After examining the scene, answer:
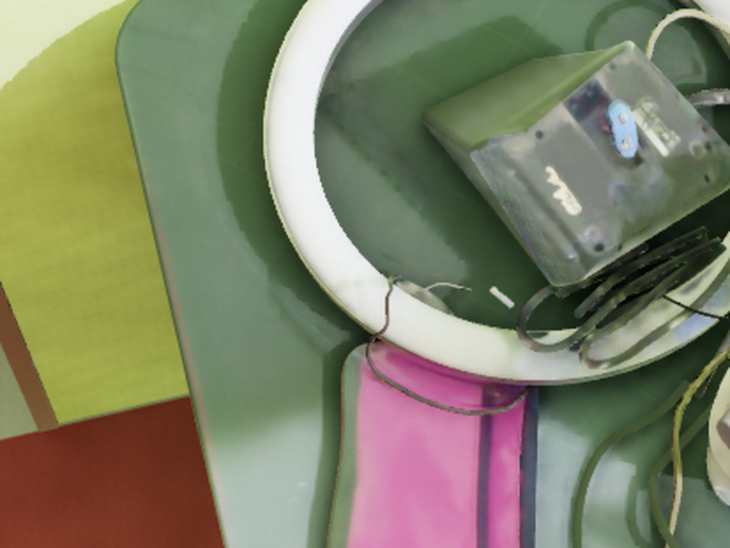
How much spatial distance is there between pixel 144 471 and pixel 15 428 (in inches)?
4.34

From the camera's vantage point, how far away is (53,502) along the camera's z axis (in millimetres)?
2167

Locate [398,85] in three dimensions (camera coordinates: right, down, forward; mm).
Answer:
(19, -107, 1558)

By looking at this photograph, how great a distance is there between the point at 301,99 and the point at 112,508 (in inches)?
28.38

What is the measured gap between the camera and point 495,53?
1.564 m

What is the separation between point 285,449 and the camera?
1477 mm

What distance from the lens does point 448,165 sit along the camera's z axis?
1.538 meters

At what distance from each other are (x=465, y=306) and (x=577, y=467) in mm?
111

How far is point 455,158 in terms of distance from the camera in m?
1.526

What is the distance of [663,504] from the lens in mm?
1459

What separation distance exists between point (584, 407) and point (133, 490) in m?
0.758

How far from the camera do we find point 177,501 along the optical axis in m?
2.165

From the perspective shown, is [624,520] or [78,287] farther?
[78,287]

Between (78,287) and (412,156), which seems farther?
(78,287)

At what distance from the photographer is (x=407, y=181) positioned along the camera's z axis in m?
1.535

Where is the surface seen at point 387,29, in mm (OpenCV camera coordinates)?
(13, -140, 1571)

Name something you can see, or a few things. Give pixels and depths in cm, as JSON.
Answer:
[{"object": "pink zip pouch", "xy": [465, 485], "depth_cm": 144.7}]
